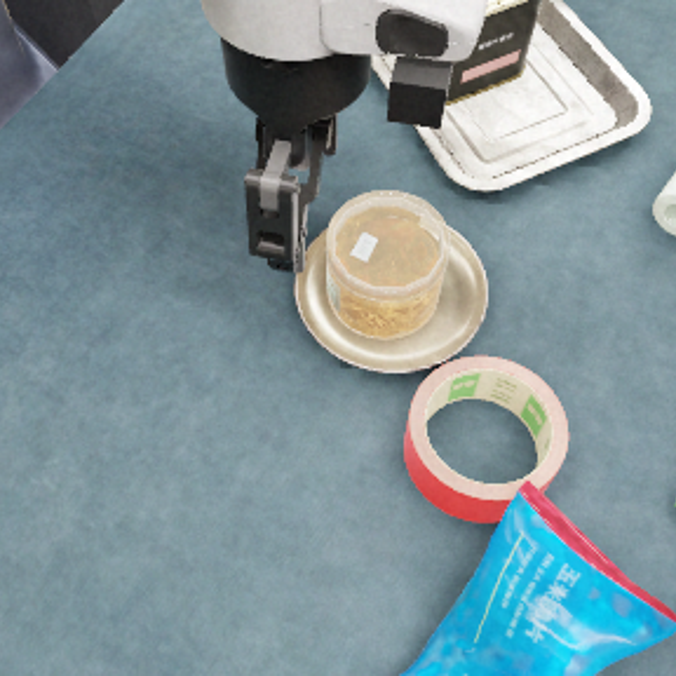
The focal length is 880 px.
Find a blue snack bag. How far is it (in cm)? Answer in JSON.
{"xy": [573, 602], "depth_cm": 48.5}
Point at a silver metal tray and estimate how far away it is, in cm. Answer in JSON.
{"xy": [599, 116], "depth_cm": 73.5}
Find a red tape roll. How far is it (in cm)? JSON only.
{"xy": [494, 372], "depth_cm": 57.7}
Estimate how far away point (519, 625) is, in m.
0.486
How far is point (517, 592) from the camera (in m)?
0.493
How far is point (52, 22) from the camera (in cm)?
97.3
